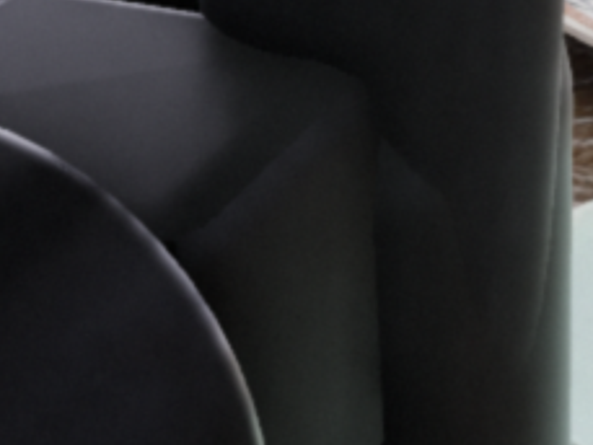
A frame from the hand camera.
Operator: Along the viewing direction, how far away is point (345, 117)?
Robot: 4.4 centimetres
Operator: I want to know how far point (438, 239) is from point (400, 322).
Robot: 0.3 centimetres
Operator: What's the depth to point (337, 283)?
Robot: 4.5 centimetres
